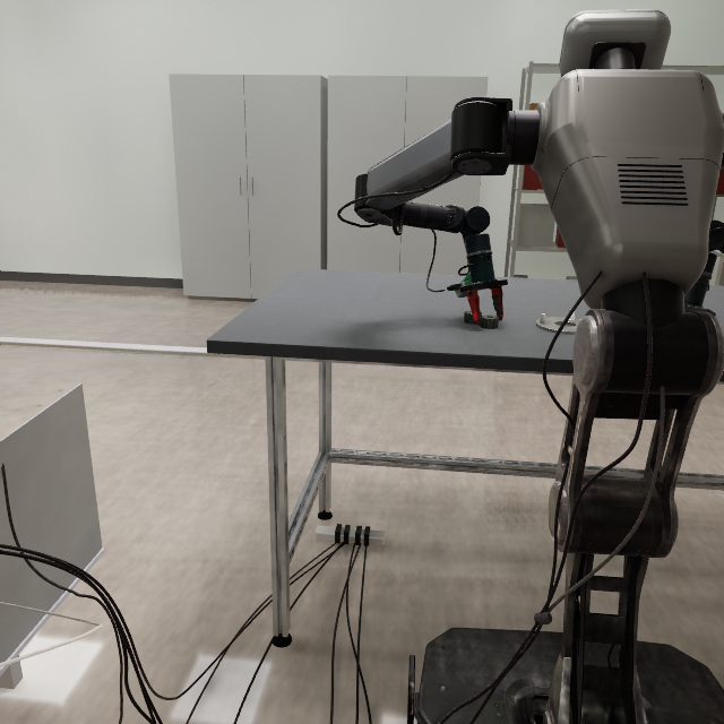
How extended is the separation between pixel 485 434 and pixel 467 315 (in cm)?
163.9

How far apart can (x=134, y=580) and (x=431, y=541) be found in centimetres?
98.6

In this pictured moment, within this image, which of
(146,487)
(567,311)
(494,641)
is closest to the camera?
(494,641)

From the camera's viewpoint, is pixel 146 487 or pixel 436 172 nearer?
pixel 436 172

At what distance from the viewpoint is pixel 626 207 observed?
0.951 metres

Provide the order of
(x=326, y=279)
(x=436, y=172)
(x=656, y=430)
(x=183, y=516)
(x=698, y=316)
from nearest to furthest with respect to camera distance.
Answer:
(x=698, y=316) < (x=656, y=430) < (x=436, y=172) < (x=326, y=279) < (x=183, y=516)

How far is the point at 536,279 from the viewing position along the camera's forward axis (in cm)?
215.9

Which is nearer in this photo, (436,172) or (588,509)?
(588,509)

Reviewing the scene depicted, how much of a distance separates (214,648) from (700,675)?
3.895 ft

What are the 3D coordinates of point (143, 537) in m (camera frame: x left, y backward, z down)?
(0.759, -2.273, 0.610)

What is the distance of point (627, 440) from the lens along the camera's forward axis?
3108 mm

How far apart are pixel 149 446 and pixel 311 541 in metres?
1.064

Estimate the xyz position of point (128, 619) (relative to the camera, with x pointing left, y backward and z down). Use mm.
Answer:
(672, -1886, 740)

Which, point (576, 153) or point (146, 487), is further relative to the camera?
point (146, 487)

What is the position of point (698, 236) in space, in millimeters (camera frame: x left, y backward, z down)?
(-474, -924, -176)

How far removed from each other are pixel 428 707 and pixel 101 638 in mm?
1038

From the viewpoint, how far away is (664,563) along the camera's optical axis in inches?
86.12

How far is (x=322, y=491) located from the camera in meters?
2.386

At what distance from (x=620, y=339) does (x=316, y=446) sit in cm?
218.9

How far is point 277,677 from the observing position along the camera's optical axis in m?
1.693

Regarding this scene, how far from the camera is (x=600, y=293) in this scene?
0.991 m

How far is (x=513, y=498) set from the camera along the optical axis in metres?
2.577

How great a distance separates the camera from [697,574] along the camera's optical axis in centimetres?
213.8
